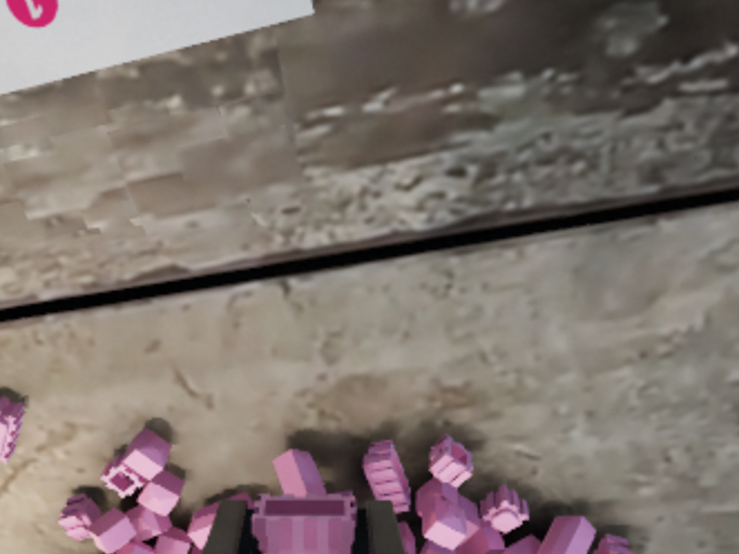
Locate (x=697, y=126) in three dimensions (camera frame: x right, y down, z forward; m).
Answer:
(0.057, -0.026, 0.149)

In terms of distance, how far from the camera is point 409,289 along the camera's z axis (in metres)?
0.17

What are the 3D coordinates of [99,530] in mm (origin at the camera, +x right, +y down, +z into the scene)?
(-63, 59, 187)

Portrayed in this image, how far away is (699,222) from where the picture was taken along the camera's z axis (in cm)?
15.7

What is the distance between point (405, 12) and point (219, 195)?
49 mm

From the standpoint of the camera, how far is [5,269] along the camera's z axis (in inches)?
6.74

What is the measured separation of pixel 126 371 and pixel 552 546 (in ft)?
0.34

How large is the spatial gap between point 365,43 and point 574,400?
87 millimetres

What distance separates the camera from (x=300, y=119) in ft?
0.50

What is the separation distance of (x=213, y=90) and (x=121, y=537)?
106 millimetres

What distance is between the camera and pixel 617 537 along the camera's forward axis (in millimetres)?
194

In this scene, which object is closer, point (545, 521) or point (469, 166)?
point (469, 166)

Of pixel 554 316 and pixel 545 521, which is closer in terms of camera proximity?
pixel 554 316

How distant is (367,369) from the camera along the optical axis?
177 millimetres

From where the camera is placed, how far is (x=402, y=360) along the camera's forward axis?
0.18 m

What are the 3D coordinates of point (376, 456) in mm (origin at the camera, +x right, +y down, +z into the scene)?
(1, 40, 182)

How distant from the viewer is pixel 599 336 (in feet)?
0.56

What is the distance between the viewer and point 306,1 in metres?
0.14

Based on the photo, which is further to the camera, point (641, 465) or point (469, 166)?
point (641, 465)

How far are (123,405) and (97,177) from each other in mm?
55

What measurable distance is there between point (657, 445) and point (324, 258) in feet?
0.27
